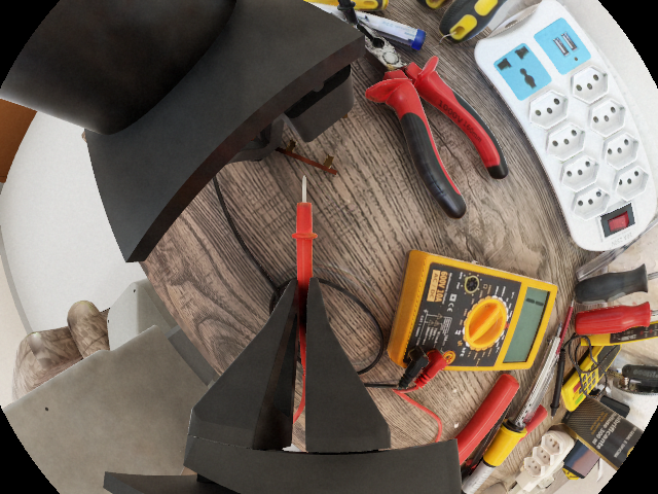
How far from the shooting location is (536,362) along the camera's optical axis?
0.533 ft

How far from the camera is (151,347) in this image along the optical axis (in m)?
0.293

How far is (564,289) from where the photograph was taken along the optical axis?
15.8 centimetres

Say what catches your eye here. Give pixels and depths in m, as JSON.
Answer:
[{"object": "red pliers", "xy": [413, 121], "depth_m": 0.124}, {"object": "white power strip", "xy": [547, 103], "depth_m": 0.107}, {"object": "soldering iron", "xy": [513, 429], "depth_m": 0.140}, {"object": "yellow multimeter", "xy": [439, 315], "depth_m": 0.132}]

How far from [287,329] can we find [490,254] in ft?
0.484

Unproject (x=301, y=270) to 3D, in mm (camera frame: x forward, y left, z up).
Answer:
(116, 13, -11)

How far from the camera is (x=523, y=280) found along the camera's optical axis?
130mm

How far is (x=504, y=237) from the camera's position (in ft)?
0.500

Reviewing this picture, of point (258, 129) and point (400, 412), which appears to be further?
point (400, 412)

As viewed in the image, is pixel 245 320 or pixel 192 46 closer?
pixel 192 46

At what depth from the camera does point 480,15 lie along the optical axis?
98 mm

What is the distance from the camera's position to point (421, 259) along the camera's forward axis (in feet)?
0.432

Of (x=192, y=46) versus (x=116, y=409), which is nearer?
(x=192, y=46)

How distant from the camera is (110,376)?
7.68 inches

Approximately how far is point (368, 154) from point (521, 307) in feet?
0.476

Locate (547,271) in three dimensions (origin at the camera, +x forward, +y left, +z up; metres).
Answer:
(0.156, -0.185, -0.020)

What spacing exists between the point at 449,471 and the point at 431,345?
0.333 feet

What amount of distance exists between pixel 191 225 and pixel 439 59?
0.712 feet
